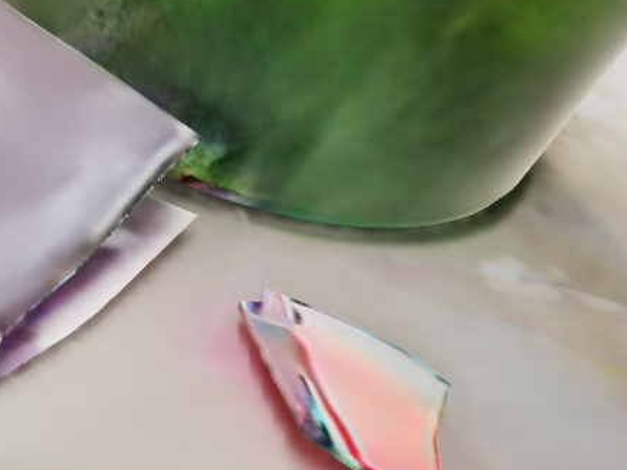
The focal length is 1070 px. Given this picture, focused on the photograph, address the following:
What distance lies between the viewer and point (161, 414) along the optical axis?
13.0cm

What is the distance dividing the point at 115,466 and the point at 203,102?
5.8 centimetres

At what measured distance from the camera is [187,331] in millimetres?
143

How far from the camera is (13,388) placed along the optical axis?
12.4 cm

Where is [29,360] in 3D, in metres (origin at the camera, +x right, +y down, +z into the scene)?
(-0.034, 0.015, 0.128)

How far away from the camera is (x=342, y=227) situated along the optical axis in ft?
0.585

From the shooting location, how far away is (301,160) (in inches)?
6.40

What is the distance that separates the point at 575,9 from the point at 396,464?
6.9 centimetres

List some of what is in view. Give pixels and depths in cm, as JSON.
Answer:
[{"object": "pink scrap", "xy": [368, 388], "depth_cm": 14.2}]

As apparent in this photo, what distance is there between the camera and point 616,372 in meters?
0.173

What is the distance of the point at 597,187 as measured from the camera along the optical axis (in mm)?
225

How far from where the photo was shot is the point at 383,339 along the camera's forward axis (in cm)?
15.5

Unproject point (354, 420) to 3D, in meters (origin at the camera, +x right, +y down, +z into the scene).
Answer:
(0.004, 0.022, 0.134)
